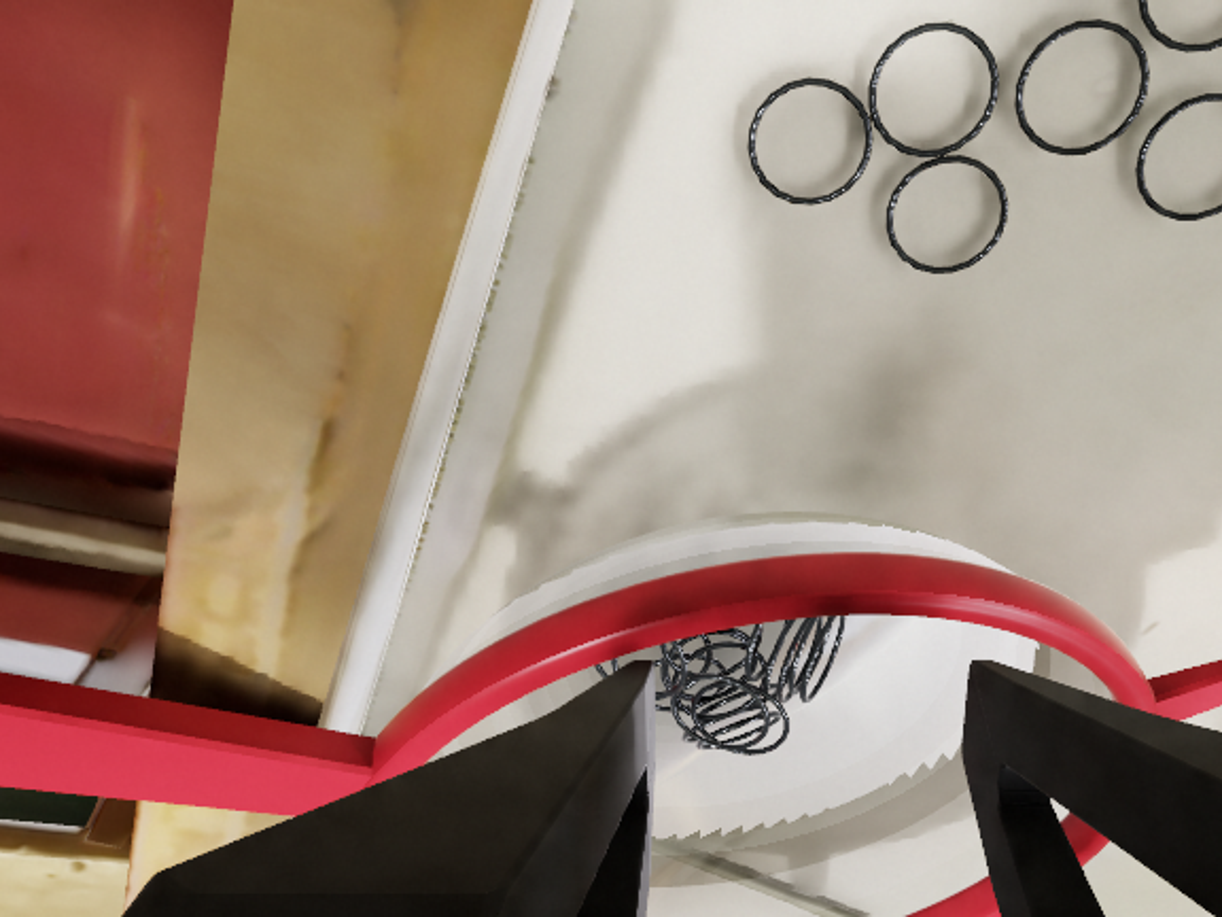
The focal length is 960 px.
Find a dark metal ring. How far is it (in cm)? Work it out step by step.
Position in the image: (873, 83)
Edge pixels: (933, 23), (933, 156)
Apparent size = 156 - 23 = 133 px
Real size: about 1.9 cm
Depth = focal length * real size / apparent size = 960 * 1.9 / 133 = 13.7 cm
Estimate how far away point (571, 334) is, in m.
0.17
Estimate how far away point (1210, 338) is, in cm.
16.2
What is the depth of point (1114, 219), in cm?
15.2
